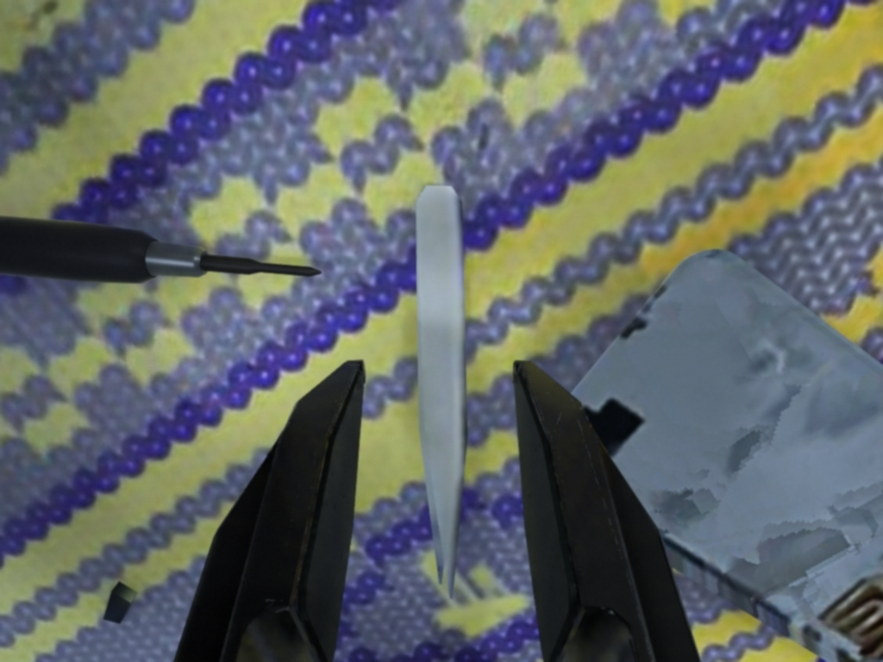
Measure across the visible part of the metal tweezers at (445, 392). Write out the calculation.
Physical size ~ 1.3 cm
Opposite edges: (418, 392), (466, 392)
Size in pixels = 466 - 418 = 48 px
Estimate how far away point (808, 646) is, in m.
0.164
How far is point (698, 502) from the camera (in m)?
0.153
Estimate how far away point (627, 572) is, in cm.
6.8
